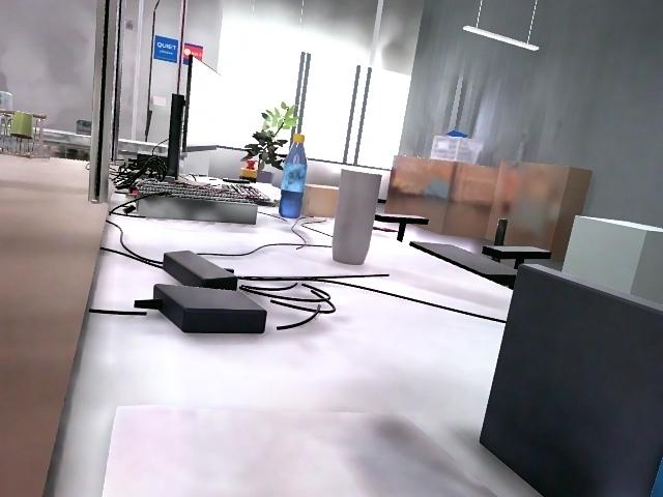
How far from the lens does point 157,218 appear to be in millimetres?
1054

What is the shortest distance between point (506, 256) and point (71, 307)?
125.1 cm

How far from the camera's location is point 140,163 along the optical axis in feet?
6.273

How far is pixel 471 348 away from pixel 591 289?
11.05 inches

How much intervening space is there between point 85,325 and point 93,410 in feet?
0.509

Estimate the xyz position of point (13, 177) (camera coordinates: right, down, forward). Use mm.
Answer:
(-875, -196, 1310)

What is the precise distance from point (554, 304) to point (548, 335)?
2.1 centimetres

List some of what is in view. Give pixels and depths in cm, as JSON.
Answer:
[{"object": "water bottle", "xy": [290, 182], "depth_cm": 132.0}, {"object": "grey cylinder", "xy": [356, 183], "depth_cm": 84.0}, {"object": "screen", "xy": [202, 104], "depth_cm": 175.5}, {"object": "green cup", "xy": [19, 128], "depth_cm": 180.0}]

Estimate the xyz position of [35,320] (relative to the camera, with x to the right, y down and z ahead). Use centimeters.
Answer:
(-27.0, 6.6, 43.3)

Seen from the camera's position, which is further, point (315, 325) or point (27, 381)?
point (315, 325)

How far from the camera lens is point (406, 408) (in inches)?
15.29

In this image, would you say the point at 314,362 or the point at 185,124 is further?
the point at 185,124

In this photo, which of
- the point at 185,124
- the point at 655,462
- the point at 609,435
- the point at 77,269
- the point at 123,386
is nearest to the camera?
the point at 655,462

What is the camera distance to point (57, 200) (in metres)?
1.058

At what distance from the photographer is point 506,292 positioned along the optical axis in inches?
32.99

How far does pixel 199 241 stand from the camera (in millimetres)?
887

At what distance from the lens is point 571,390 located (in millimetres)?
287

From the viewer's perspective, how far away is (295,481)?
257mm
